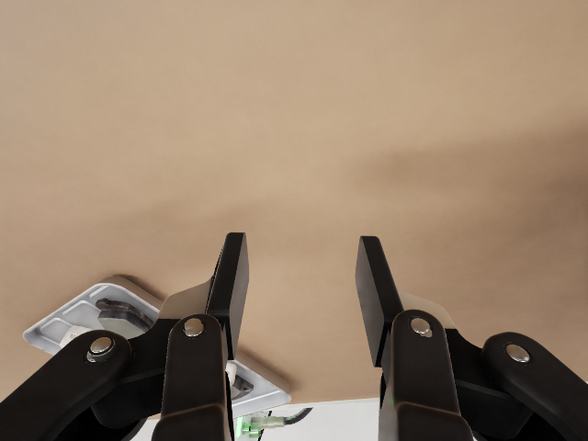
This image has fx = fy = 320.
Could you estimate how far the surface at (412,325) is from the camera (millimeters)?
73 mm
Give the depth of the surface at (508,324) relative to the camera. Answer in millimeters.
277 mm
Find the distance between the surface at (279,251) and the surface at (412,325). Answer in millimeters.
159 mm
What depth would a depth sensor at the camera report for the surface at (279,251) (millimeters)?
228 mm
